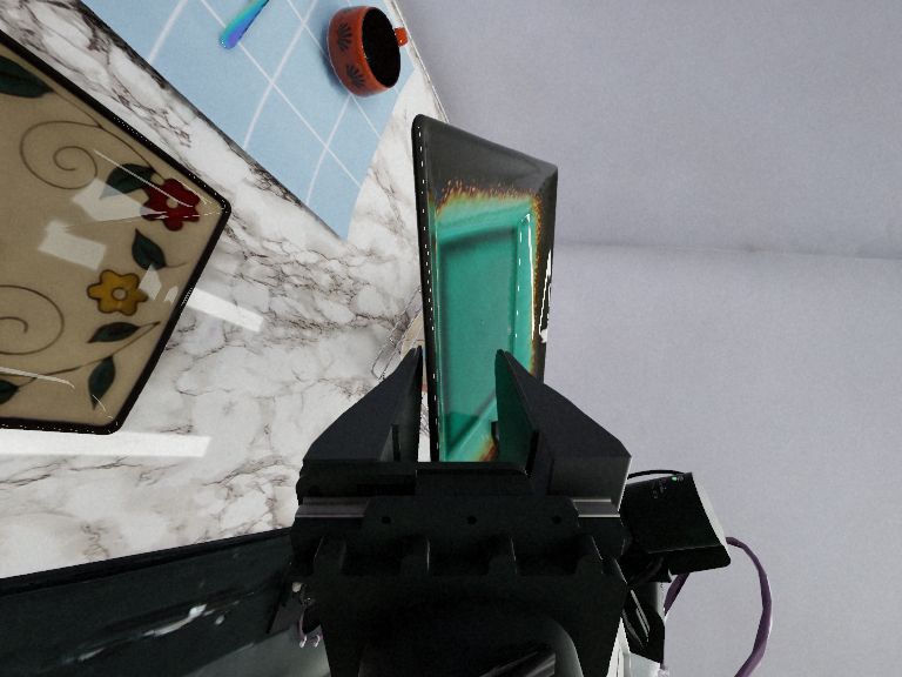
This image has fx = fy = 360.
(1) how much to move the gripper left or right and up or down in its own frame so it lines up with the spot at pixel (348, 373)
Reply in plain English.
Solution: Shift 6.2 inches left and 6.3 inches down.
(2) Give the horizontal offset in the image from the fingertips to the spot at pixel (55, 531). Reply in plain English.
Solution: From here, 12.0 inches left.
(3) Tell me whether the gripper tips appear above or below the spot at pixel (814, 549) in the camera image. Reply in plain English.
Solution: The gripper tips appear above the spot at pixel (814, 549) in the camera image.
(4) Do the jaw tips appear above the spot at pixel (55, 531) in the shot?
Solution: Yes.
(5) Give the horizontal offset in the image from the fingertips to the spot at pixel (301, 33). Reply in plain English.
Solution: From here, 6.5 inches left.
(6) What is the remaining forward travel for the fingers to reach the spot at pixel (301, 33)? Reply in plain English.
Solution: About 12.5 inches.
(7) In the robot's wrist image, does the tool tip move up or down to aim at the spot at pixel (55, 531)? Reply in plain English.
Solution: It's down.
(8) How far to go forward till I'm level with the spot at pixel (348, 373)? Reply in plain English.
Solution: About 12.8 inches.
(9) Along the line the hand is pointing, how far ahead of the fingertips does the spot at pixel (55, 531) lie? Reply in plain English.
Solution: 1.8 inches more.
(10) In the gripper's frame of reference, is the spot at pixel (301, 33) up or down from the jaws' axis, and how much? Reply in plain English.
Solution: Just 9.7 inches up.
